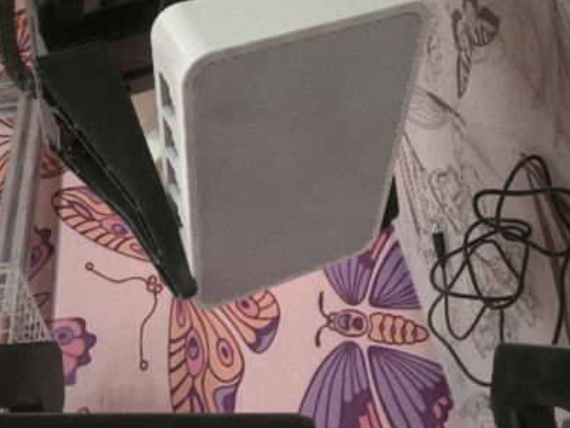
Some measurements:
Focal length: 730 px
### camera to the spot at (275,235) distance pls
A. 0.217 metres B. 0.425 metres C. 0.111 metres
A

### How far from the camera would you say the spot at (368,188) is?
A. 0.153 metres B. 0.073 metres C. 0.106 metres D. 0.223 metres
D

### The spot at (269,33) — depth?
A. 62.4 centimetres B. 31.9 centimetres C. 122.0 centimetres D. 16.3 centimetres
D

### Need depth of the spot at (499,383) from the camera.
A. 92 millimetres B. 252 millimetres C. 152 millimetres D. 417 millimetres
C

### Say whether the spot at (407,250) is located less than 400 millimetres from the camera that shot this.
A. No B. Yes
A

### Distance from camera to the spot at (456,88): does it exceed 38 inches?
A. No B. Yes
A

